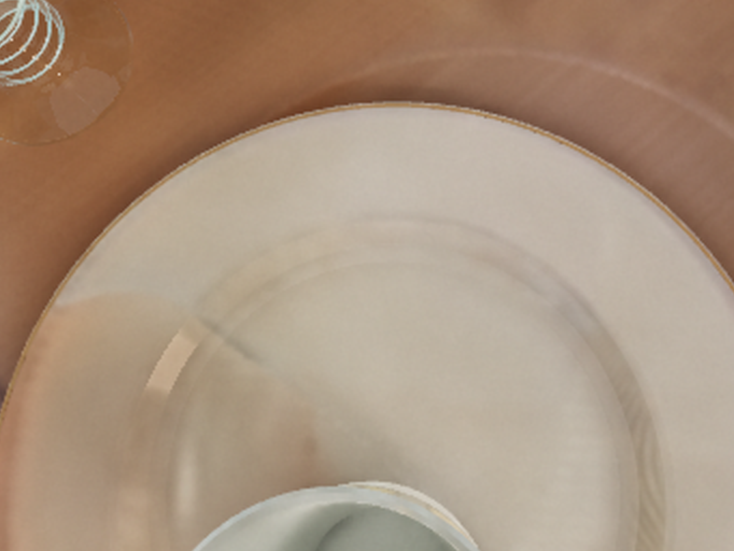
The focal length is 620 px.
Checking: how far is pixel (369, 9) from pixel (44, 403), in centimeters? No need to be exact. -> approx 19 centimeters
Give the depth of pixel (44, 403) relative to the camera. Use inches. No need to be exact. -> The depth is 9 inches.
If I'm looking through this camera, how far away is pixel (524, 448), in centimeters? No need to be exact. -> Estimated at 21 centimeters.
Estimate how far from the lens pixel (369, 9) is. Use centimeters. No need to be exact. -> Depth: 25 centimeters.
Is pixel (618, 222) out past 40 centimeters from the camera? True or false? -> False.
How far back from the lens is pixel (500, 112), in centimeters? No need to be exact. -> I'd say 23 centimeters.
